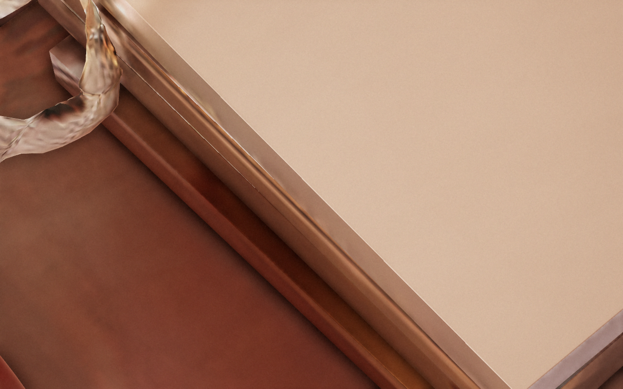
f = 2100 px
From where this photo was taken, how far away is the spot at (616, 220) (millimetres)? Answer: 480
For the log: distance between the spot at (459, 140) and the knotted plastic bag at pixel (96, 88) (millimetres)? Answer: 96
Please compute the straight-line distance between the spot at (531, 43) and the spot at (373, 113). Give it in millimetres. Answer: 43
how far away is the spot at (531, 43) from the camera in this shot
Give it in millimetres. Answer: 503
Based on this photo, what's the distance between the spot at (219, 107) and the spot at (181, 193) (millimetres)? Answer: 52
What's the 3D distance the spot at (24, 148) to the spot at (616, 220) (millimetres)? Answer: 150
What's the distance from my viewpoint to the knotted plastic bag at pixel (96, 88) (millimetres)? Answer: 525
